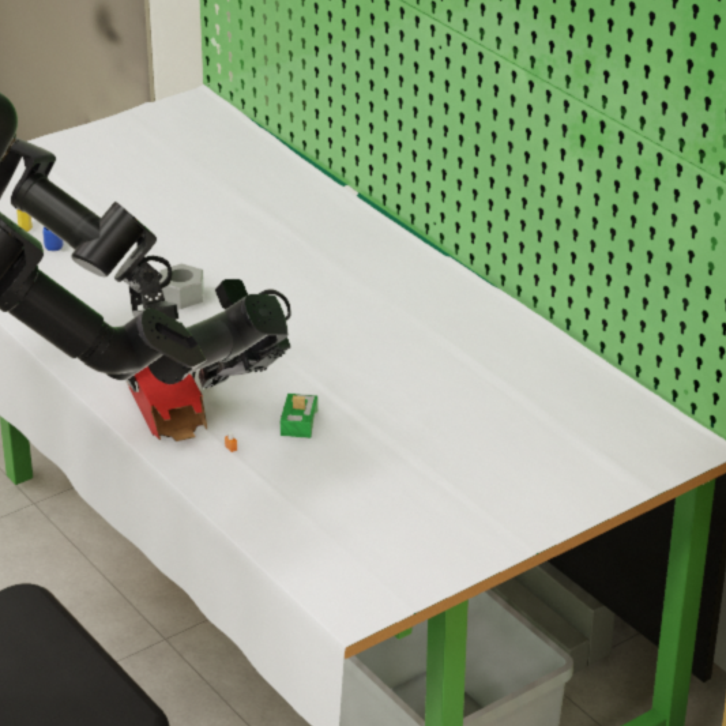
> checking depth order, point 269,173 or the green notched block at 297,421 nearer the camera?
green notched block at 297,421
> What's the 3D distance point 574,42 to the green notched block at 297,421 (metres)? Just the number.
0.85
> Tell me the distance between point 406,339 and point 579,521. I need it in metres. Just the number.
0.63
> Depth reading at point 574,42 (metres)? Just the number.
3.75
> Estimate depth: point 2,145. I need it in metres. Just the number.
3.34
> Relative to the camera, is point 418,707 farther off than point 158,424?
yes
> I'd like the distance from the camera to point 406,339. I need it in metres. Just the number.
4.04
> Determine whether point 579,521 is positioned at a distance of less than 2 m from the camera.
no
